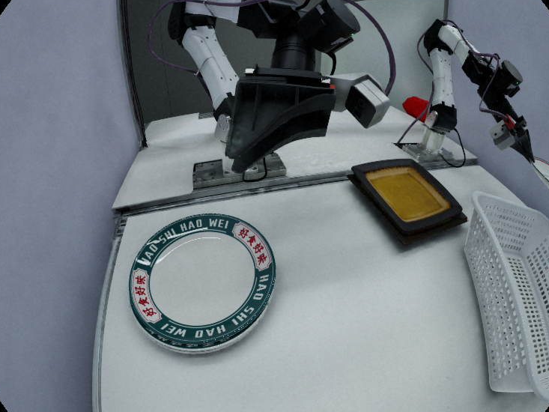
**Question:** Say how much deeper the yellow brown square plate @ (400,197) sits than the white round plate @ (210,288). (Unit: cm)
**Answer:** 14.8 cm

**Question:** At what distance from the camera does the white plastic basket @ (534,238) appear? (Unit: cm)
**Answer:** 26.3 cm

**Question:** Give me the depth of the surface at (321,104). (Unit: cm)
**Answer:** 21.4 cm

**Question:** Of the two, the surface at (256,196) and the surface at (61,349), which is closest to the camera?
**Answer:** the surface at (61,349)

